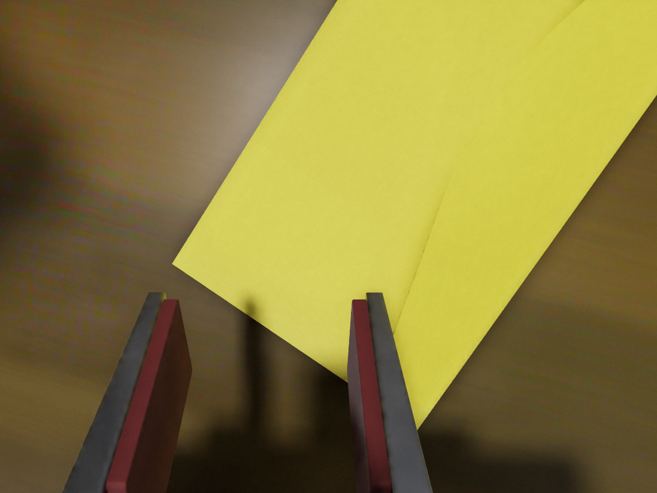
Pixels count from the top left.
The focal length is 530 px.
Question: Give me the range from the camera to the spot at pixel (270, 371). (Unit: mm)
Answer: The camera is 202 millimetres from the spot at pixel (270, 371).

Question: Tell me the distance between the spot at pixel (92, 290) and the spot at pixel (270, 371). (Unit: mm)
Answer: That's roughly 76 millimetres.

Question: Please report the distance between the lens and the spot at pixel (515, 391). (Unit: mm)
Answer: About 197 millimetres.

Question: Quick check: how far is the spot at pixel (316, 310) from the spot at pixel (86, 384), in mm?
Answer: 97 millimetres

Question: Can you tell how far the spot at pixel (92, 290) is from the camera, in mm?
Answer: Close to 204 millimetres.

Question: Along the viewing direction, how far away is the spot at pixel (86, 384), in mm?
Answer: About 206 millimetres.

